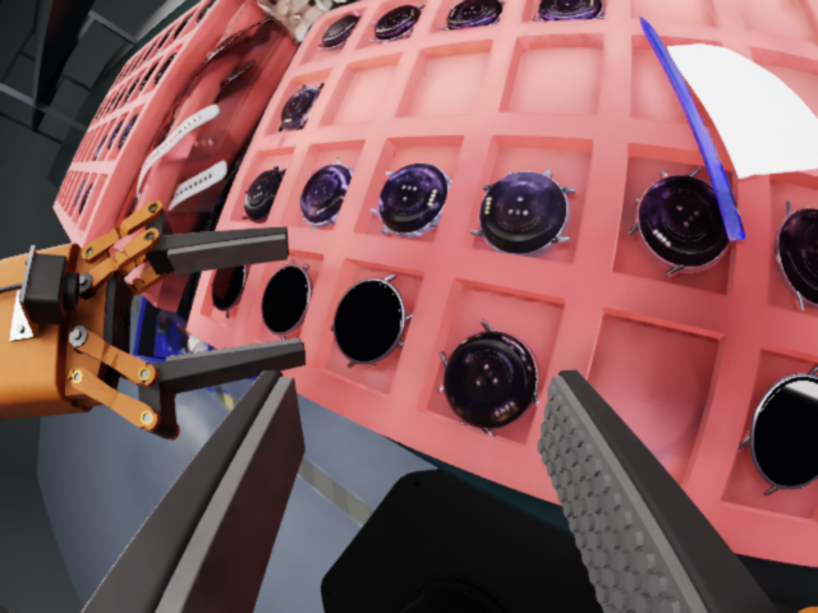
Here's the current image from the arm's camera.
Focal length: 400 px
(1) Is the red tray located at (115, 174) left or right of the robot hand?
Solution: That's left.
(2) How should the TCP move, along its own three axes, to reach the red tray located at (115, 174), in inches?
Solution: It's 10.5 in left, 2.9 in up and 8.9 in forward.
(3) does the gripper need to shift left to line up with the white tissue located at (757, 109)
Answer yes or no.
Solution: no
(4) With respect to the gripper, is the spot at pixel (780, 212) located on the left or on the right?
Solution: I'd say right.
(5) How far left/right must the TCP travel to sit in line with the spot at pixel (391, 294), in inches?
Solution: Estimate: 0.4 in left.
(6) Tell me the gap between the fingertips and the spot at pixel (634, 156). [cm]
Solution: I estimate 15.6 cm.
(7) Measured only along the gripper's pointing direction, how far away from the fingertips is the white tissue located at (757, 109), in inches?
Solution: About 2.3 in.
